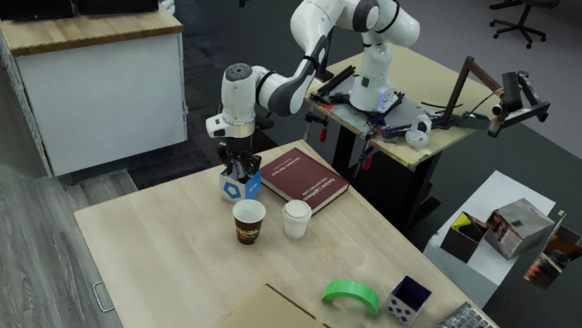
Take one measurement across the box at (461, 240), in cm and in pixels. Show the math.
Real span ≈ 16.3 cm
Edge pixels: (453, 255), (475, 218)
Span in pixels = √((475 − 453)² + (255 − 218)²) = 43 px
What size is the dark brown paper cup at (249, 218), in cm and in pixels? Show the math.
Real span ≈ 12.7 cm
Edge pixels: (249, 199), (249, 244)
Span in pixels = 244 − 199 = 45 px
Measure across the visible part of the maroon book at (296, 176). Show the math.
Real span ≈ 24.4 cm
Edge pixels: (273, 161), (332, 201)
Span in pixels = √((332 − 273)² + (201 − 161)²) = 71 px
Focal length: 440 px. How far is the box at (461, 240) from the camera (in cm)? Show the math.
Distance from the camera = focal length × real span ÷ span in pixels = 440 × 16.3 ÷ 43 = 166.8 cm
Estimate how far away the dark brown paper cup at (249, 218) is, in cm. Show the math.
Distance from the camera = focal length × real span ÷ span in pixels = 440 × 12.7 ÷ 45 = 124.2 cm
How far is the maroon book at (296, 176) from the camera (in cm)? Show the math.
Distance from the camera = focal length × real span ÷ span in pixels = 440 × 24.4 ÷ 71 = 151.2 cm
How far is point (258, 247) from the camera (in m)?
1.244
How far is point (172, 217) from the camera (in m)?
1.291
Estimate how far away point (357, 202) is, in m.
1.428
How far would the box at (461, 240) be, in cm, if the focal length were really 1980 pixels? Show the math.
Distance from the camera = focal length × real span ÷ span in pixels = 1980 × 16.3 ÷ 43 = 750.6 cm
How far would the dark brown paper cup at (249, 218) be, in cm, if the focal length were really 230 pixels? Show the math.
Distance from the camera = focal length × real span ÷ span in pixels = 230 × 12.7 ÷ 45 = 64.9 cm
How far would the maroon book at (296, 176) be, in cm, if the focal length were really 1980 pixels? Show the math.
Distance from the camera = focal length × real span ÷ span in pixels = 1980 × 24.4 ÷ 71 = 680.5 cm
